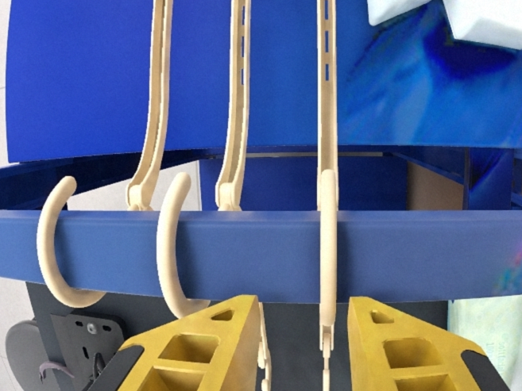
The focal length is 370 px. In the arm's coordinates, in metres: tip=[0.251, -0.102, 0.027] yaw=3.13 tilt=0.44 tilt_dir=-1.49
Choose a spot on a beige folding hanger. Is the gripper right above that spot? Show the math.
Beige folding hanger: pixel (326, 136)
Spot straight below the gripper: (303, 298)
Gap right in the picture ≈ 0.005 m
Gap up in the picture ≈ 0.045 m
Picture right, in the arm's axes = (cos(yaw), sin(yaw)) = (cos(3.13), sin(3.13)) = (-1.000, 0.012)
Picture up, in the arm's axes = (-sin(yaw), cos(yaw)) = (-0.012, -1.000)
Move = gap right * picture right + gap up * picture up = 0.005 * (-1.000, 0.012) + 0.045 * (-0.012, -1.000) = (-0.006, -0.045) m
New position = tip + move = (0.251, -0.102) + (-0.006, -0.045) = (0.245, -0.147) m
Distance to move = sqrt((-0.006)^2 + (-0.045)^2) = 0.045 m
Lined up (within 0.02 m)? 0.045 >= 0.02, so no
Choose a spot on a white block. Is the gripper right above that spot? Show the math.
White block: pixel (483, 9)
Spot straight below the gripper: (303, 298)
Gap right in the picture ≈ 0.117 m
Gap up in the picture ≈ 0.139 m
Picture right, in the arm's axes = (cos(yaw), sin(yaw)) = (cos(3.13), sin(3.13)) = (-1.000, 0.012)
Picture up, in the arm's axes = (-sin(yaw), cos(yaw)) = (-0.012, -1.000)
Move = gap right * picture right + gap up * picture up = 0.117 * (-1.000, 0.012) + 0.139 * (-0.012, -1.000) = (-0.119, -0.138) m
New position = tip + move = (0.251, -0.102) + (-0.119, -0.138) = (0.132, -0.240) m
Distance to move = sqrt((-0.119)^2 + (-0.138)^2) = 0.182 m
Lined up (within 0.02 m)? 0.182 >= 0.02, so no
